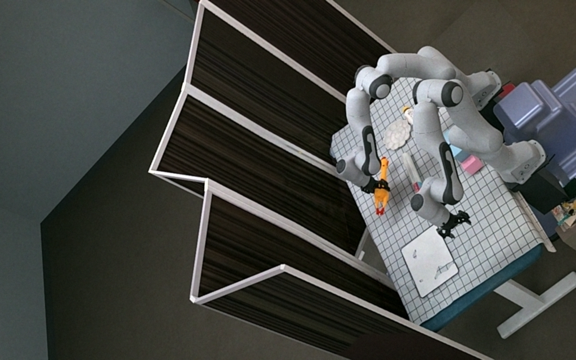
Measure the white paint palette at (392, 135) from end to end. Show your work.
Real span ≈ 17.0 cm
Opposite edges: (383, 141), (410, 127)
Span in pixels = √((410 − 383)² + (141 − 127)²) = 30 px
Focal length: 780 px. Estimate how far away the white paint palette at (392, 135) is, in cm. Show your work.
Depth = focal length × real span / span in pixels = 780 × 17.0 / 30 = 442.0 cm
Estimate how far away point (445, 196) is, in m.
3.12
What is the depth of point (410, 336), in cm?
344.0
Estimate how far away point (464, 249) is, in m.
3.57
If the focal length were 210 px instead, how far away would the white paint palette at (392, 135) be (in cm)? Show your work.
Depth = focal length × real span / span in pixels = 210 × 17.0 / 30 = 119.0 cm
